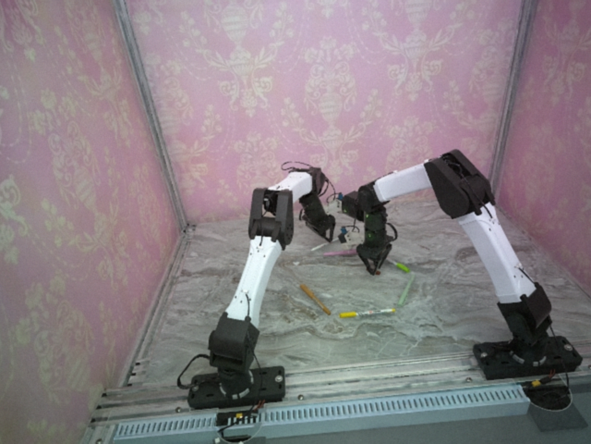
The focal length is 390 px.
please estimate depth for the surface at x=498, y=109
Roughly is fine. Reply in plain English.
Somewhere near 1.33 m.
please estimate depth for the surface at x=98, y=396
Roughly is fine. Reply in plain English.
Somewhere near 0.85 m.
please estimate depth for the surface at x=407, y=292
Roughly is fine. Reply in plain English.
Somewhere near 1.03 m.
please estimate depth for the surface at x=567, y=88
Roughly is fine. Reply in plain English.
Somewhere near 1.05 m.
